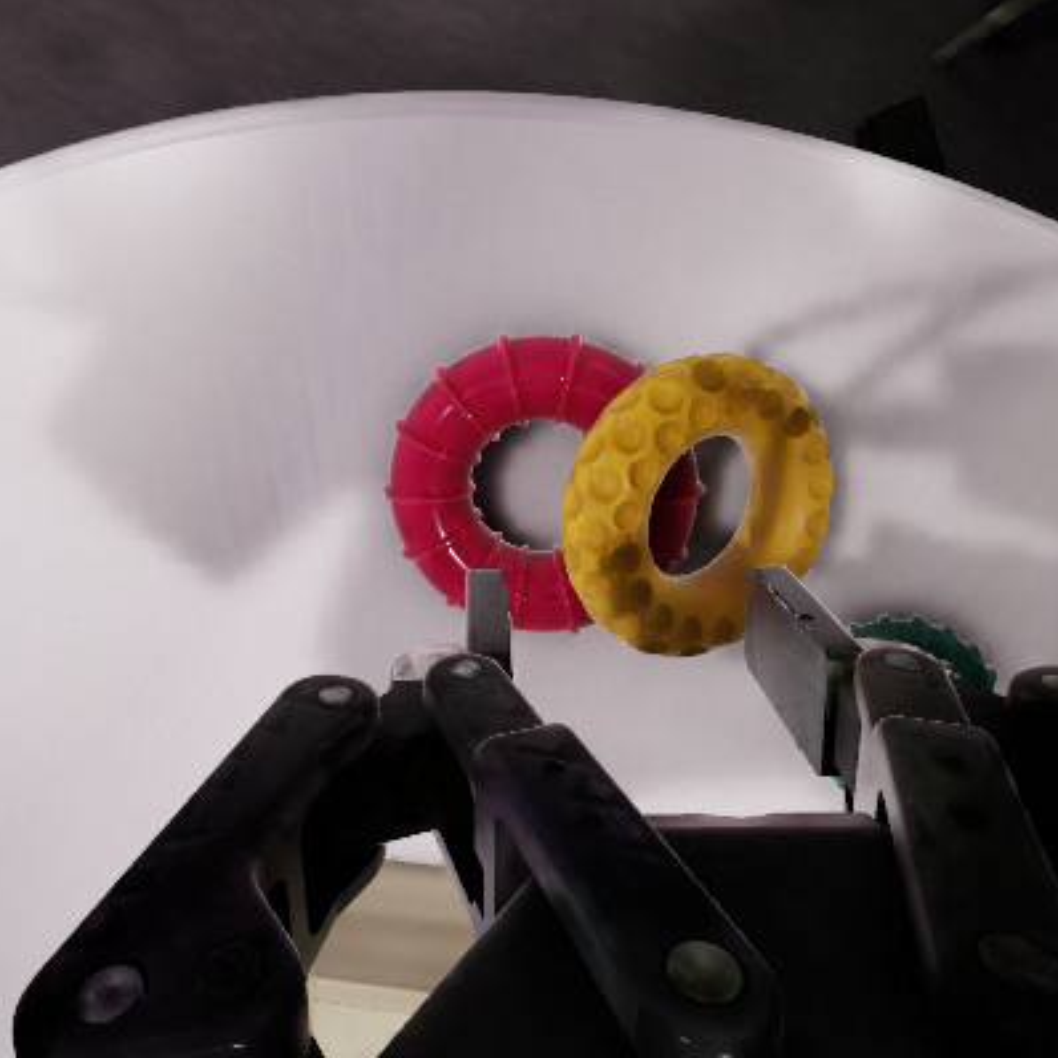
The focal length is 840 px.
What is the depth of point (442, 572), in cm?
25.3
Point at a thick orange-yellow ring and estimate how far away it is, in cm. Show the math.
Location: (684, 400)
Edges: (587, 611), (805, 393)
Apparent size = √((805 − 587)² + (611 − 393)²) = 308 px
Physical size ≈ 8.5 cm
Distance = focal length × physical size ÷ apparent size = 840 × 8.5 ÷ 308 = 23.2 cm
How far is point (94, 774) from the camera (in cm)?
31.3
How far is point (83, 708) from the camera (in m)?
0.307
